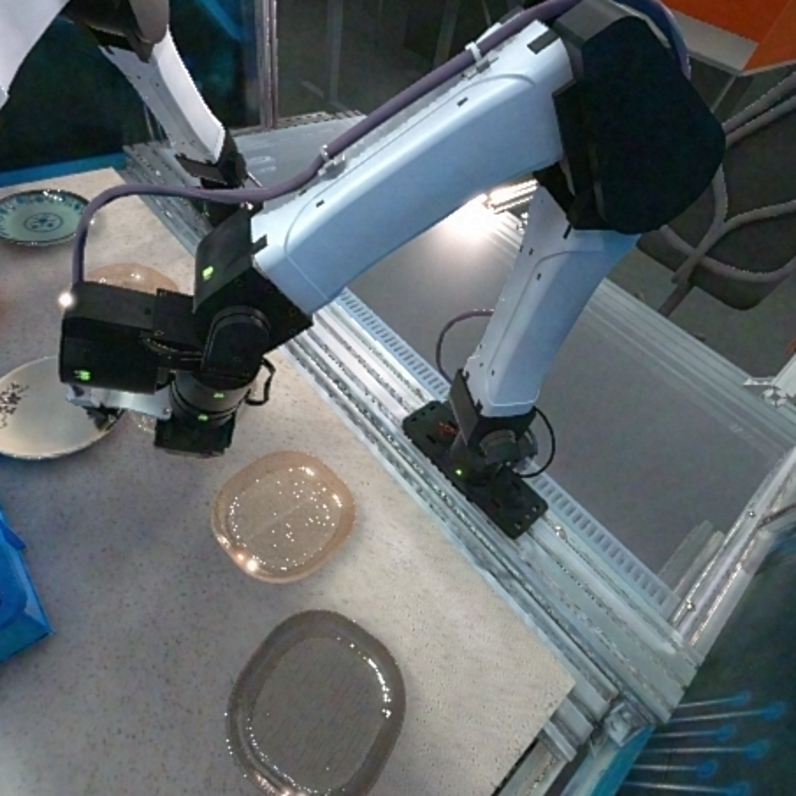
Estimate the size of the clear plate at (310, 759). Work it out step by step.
True size ≈ 14.2 cm
Edges: (244, 666), (386, 760)
Size in the image = sqrt((386 - 244)^2 + (760 - 666)^2) = 170 px
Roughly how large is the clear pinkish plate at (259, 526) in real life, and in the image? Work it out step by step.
True size ≈ 14.3 cm
Edges: (235, 563), (330, 468)
Size in the image = sqrt((330 - 235)^2 + (563 - 468)^2) = 134 px
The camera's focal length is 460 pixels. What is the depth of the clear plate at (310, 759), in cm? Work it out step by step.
Depth = focal length * true size / size in the image = 460 * 14.2 / 170 = 38.4 cm
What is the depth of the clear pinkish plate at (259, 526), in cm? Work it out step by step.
Depth = focal length * true size / size in the image = 460 * 14.3 / 134 = 49.1 cm
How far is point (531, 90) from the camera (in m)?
0.211
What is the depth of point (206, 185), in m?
0.740
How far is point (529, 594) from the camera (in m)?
0.521
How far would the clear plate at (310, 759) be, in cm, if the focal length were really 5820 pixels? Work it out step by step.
Depth = focal length * true size / size in the image = 5820 * 14.2 / 170 = 486.1 cm
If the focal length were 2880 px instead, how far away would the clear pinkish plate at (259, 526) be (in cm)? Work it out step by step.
Depth = focal length * true size / size in the image = 2880 * 14.3 / 134 = 307.3 cm
